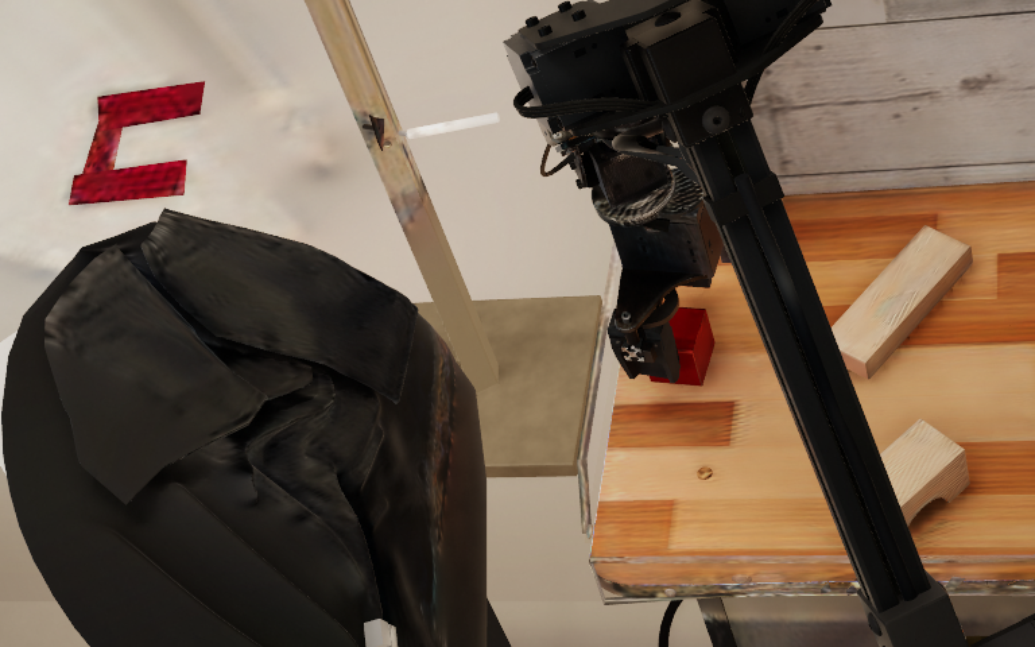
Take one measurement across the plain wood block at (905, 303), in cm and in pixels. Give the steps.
Physical size ≈ 3.2 cm
Endpoints: (876, 277), (922, 319)
Apparent size = √((922 − 876)² + (319 − 277)²) = 62 px
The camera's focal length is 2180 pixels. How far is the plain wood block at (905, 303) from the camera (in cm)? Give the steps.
Depth = focal length × physical size ÷ apparent size = 2180 × 3.2 ÷ 62 = 112.5 cm
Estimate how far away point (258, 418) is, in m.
1.190
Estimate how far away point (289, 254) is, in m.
1.247
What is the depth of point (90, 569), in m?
1.162
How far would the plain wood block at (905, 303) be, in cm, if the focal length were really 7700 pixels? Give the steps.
Depth = focal length × physical size ÷ apparent size = 7700 × 3.2 ÷ 62 = 397.4 cm
